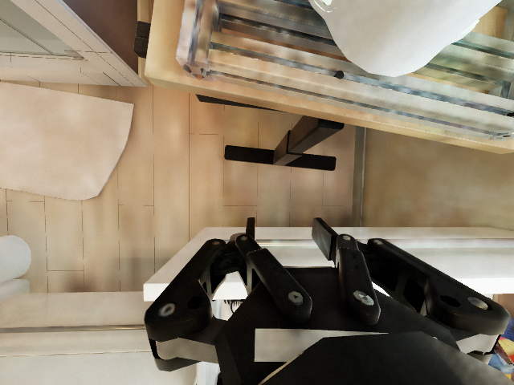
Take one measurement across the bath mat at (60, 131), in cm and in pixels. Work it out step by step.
Real span ≈ 58.2 cm
Opposite edges: (49, 196), (67, 92)
Span in the image = √((67 - 49)² + (196 - 92)²) = 106 px
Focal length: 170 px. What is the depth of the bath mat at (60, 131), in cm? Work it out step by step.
Depth = focal length × real span / span in the image = 170 × 58.2 / 106 = 93.3 cm
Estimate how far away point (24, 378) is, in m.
0.348
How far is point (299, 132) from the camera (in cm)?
43.3
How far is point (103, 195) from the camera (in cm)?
94.9
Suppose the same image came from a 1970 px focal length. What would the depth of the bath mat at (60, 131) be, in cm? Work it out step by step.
Depth = focal length × real span / span in the image = 1970 × 58.2 / 106 = 1081.6 cm
